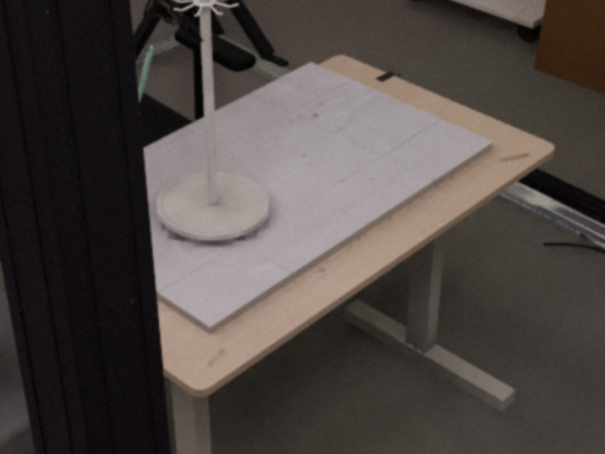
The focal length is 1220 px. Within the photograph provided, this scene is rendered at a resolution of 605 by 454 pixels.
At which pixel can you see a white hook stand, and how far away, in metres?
[197, 210], 2.243 metres

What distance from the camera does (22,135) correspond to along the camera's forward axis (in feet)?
2.475

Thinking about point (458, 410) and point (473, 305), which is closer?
point (458, 410)

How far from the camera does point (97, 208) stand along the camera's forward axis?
79.8 centimetres

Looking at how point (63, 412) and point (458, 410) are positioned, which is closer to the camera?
point (63, 412)

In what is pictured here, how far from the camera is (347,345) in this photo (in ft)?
9.596

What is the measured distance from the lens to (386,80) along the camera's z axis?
2730 millimetres

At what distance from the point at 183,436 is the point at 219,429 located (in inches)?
15.28

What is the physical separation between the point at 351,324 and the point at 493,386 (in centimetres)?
40.2

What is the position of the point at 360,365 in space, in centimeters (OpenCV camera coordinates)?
(13.5, 32.4, 286.6)

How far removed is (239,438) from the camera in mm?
2671

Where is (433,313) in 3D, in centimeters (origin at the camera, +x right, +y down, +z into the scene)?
(29.6, 19.7, 279.5)

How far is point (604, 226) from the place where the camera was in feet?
10.740

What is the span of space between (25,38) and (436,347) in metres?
2.246

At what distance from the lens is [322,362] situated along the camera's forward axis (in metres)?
2.876

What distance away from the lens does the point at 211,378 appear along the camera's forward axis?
1941 millimetres

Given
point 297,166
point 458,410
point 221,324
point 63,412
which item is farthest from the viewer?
point 458,410

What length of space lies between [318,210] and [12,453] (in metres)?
0.754
